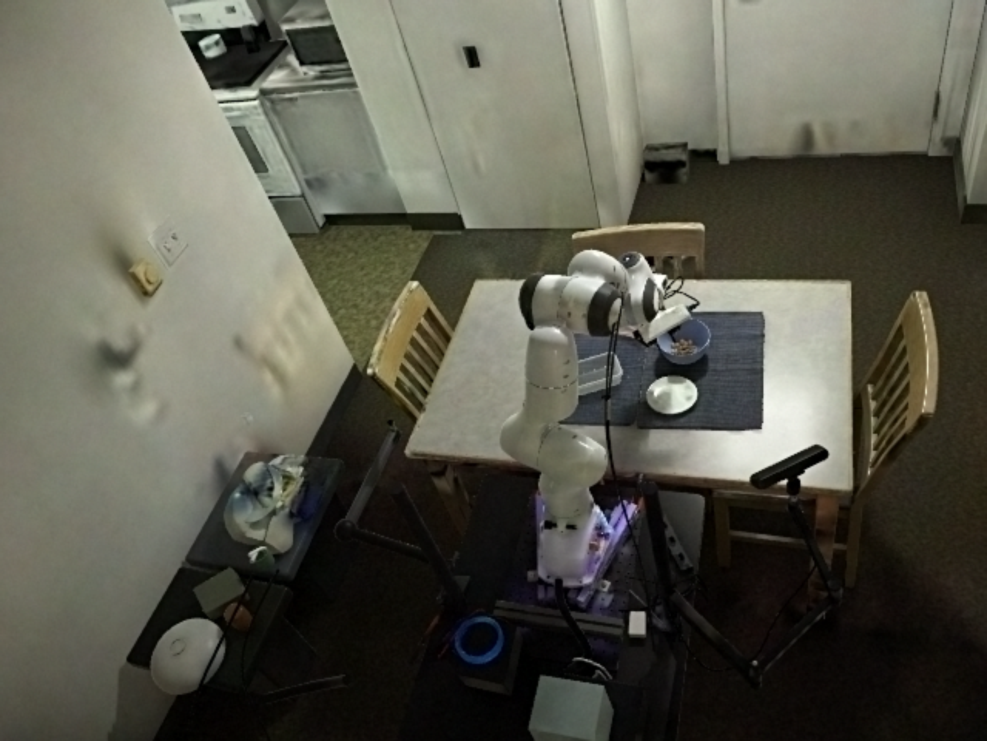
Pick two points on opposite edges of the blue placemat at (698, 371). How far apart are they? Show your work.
True size ≈ 33.1 cm
Edge pixels: (643, 371), (763, 371)
Size in pixels = 763 - 643 = 120 px
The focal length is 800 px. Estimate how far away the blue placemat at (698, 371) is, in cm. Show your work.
Depth = focal length * true size / size in pixels = 800 * 33.1 / 120 = 220.7 cm
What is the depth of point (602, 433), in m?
2.233
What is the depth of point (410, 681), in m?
2.675
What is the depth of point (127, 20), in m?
2.361
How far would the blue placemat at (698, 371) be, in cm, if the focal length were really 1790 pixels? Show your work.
Depth = focal length * true size / size in pixels = 1790 * 33.1 / 120 = 493.7 cm
